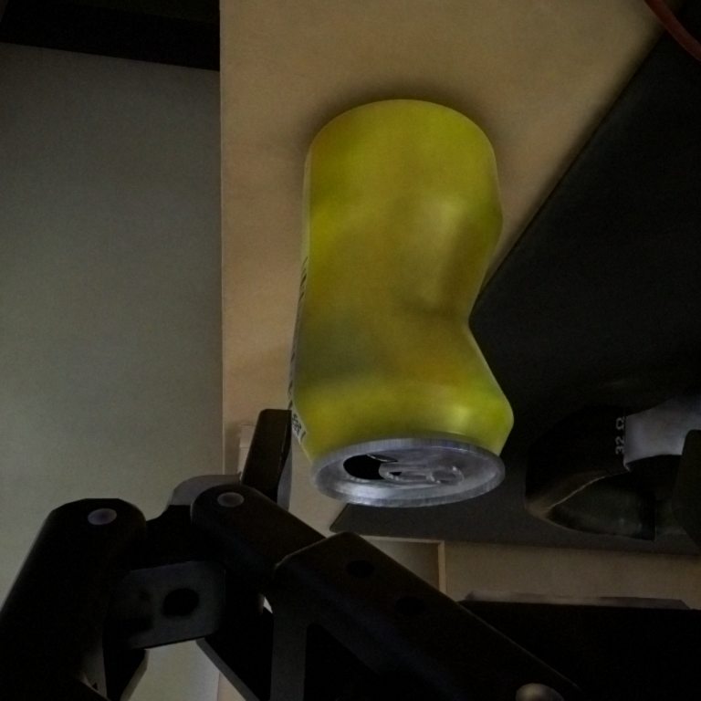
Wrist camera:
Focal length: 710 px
Prompt: What's the distance from my viewpoint to the red mouse cable at column 660, row 5 (centimetres)?
Response: Along the camera's viewing axis, the red mouse cable at column 660, row 5 is 19.5 cm out.

Prompt: camera to the black headphones at column 573, row 463 distance pls
In centimetres, please.
Response: From the lens, the black headphones at column 573, row 463 is about 38.0 cm away.

Prompt: how far between pixel column 119, row 453 and the yellow drink can at column 390, row 302
In centimetres, please.
Response: Straight-line distance, pixel column 119, row 453 to the yellow drink can at column 390, row 302: 63.0 cm.

Prompt: Checking: how far is the yellow drink can at column 390, row 302 from my camera right now (centimetres)?
Response: The distance between the lens and the yellow drink can at column 390, row 302 is 19.4 cm.

